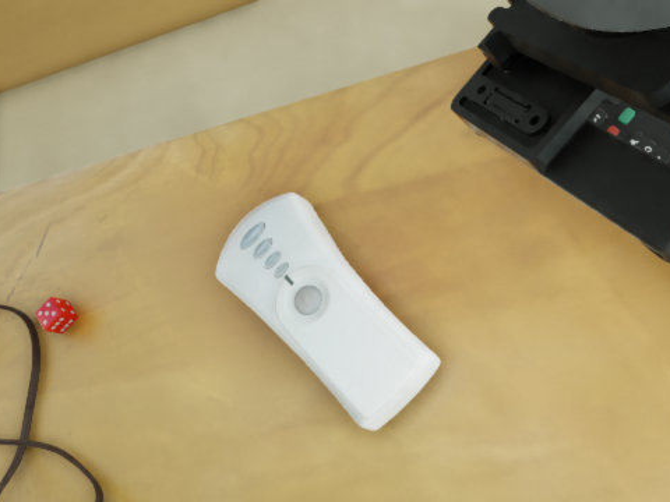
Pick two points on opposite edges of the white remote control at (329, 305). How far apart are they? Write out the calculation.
Physical size: about 4.8 cm
Endpoints: (288, 346), (359, 277)
Size in the image = sqrt((359 - 288)^2 + (346 - 277)^2) = 99 px
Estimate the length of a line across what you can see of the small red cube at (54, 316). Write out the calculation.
Physical size: about 2.2 cm
Endpoints: (43, 328), (69, 302)
Size in the image = sqrt((69 - 43)^2 + (328 - 302)^2) = 37 px
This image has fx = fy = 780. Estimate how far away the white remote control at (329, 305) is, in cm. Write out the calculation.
Depth = focal length * physical size / size in the image = 780 * 4.8 / 99 = 37.8 cm
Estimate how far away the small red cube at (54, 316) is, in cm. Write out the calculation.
Depth = focal length * physical size / size in the image = 780 * 2.2 / 37 = 46.4 cm
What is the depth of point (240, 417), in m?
0.417
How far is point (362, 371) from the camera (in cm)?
36.2
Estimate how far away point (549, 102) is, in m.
0.236
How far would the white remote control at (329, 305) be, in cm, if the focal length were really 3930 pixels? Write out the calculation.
Depth = focal length * physical size / size in the image = 3930 * 4.8 / 99 = 190.5 cm
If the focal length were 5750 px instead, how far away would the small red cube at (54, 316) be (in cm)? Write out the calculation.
Depth = focal length * physical size / size in the image = 5750 * 2.2 / 37 = 341.9 cm
